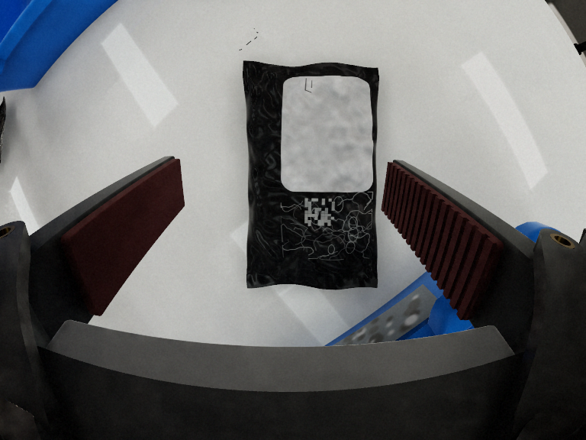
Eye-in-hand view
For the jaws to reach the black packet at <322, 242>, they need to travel 2 cm right, 4 cm down and 1 cm forward.
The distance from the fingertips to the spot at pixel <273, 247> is 5 cm.
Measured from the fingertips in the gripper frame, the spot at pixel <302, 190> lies 1 cm right, 1 cm down and 2 cm forward.
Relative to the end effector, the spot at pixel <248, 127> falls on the left.
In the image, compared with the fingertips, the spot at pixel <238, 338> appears lower.
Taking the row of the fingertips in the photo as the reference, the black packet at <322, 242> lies below it.
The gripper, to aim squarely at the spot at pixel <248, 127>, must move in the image up.
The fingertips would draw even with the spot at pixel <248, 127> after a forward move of 4 cm.
